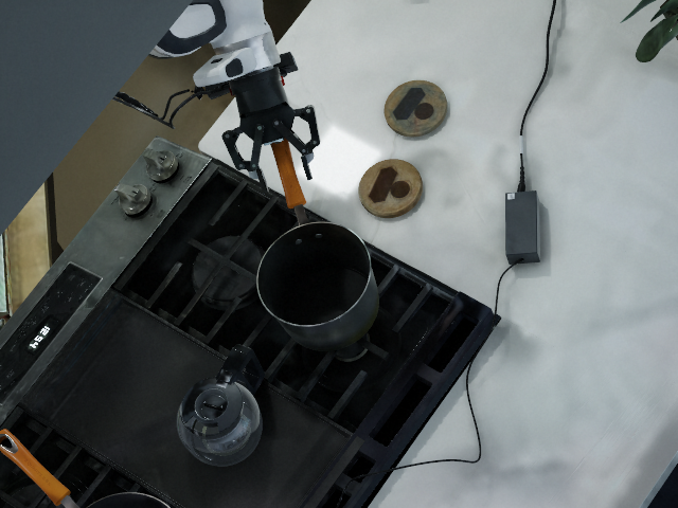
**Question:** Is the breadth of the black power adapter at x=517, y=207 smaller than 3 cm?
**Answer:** No.

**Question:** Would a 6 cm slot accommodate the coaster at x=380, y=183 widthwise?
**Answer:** No.

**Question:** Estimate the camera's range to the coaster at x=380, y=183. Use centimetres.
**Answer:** 389

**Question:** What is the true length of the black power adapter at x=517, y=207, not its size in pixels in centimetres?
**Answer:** 11

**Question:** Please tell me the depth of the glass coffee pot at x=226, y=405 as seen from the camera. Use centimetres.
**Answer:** 365

